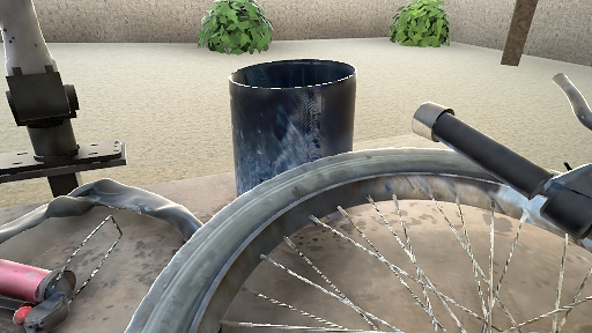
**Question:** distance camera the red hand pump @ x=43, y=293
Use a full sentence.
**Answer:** The red hand pump @ x=43, y=293 sits 0.328 m from the camera.

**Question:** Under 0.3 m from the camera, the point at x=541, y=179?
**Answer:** yes

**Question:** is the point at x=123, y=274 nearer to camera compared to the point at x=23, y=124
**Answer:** yes

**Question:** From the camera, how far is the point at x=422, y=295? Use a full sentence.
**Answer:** The z-distance from the camera to the point at x=422, y=295 is 0.370 m.

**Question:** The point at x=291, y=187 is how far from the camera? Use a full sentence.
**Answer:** The point at x=291, y=187 sits 0.336 m from the camera.

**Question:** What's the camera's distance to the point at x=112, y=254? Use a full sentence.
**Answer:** The camera is separated from the point at x=112, y=254 by 0.413 m.

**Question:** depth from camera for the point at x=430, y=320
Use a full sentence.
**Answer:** Seen from the camera, the point at x=430, y=320 lies at a depth of 0.342 m.

